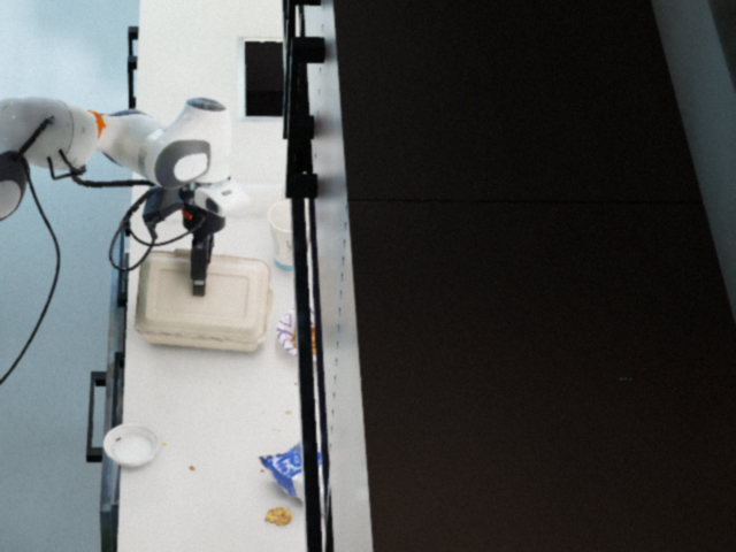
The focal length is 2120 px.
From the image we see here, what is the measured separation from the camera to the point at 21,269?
514.9 centimetres

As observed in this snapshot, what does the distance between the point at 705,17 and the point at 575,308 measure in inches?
13.14

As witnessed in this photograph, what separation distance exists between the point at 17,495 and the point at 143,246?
36.14 inches

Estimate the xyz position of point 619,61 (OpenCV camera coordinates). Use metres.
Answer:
(0.257, -0.220, 2.169)

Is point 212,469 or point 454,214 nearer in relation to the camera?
point 454,214

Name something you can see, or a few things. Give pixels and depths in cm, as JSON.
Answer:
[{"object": "white round lid", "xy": [122, 450], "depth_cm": 357.5}, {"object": "beige takeaway container", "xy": [234, 299], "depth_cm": 369.0}]

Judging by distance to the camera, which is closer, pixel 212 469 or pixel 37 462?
pixel 212 469

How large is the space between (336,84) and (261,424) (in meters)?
1.561

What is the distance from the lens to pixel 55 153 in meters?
3.303

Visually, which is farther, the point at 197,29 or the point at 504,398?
the point at 197,29

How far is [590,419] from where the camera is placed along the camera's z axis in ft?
5.884

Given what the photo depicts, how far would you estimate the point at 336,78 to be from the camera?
84.81 inches

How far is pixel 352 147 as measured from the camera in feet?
6.698

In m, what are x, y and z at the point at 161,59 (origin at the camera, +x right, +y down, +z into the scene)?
(-0.427, -0.449, 4.384)

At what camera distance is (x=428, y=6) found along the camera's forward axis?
2221 millimetres

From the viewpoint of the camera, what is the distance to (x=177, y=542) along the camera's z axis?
11.281ft

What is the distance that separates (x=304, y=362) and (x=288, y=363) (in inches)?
36.59

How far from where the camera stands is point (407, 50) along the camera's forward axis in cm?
216.3
